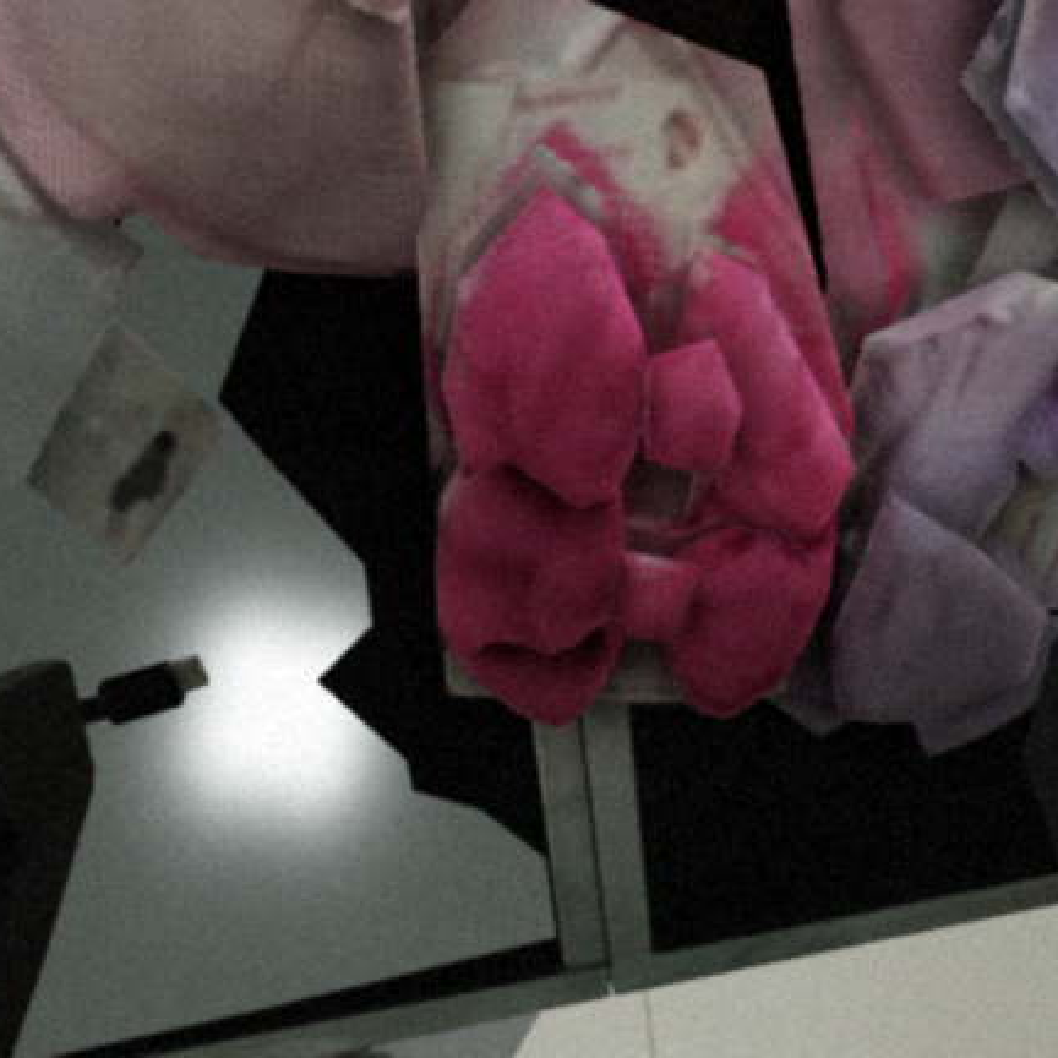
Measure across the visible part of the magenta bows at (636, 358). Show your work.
Real span ≈ 12.6 cm
Edge pixels: (618, 12), (655, 705)
Span in pixels = √((655 − 618)² + (705 − 12)²) = 694 px
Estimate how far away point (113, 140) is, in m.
0.161
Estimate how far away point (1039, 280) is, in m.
0.187
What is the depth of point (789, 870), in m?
0.252
